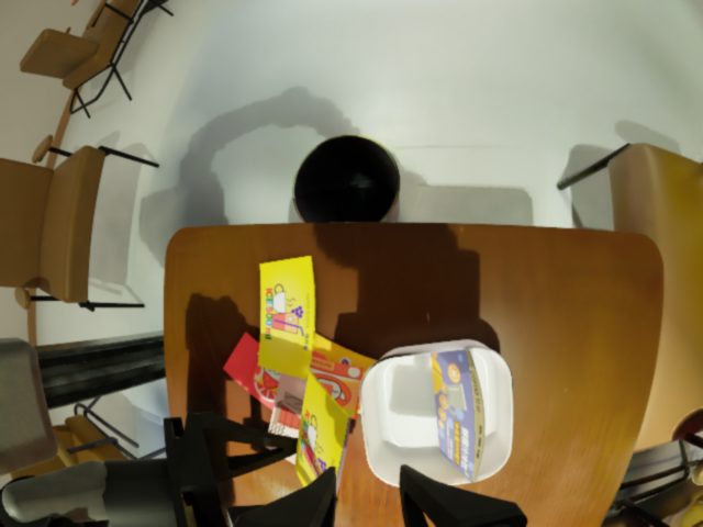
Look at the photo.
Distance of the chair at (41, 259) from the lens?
Its depth is about 89.9 cm.
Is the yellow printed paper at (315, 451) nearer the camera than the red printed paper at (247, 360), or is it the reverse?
The yellow printed paper is closer to the camera.
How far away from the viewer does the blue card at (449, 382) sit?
Estimated at 22.8 cm.
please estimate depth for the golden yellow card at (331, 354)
It's 28.5 cm away.
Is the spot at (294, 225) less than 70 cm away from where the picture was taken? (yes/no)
yes
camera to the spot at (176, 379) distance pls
I'd say 34.1 cm.
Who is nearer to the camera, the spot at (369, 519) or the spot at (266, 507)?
It looks like the spot at (266, 507) is nearer.
